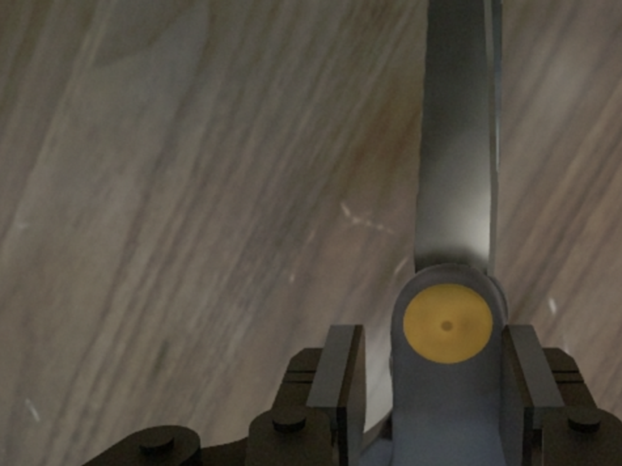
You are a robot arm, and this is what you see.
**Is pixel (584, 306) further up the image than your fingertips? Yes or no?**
Yes

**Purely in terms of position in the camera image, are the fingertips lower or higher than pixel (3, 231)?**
Lower

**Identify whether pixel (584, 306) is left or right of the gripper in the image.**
Right

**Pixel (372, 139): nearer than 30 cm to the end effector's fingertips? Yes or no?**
Yes

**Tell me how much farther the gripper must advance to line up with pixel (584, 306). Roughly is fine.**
Approx. 10 cm

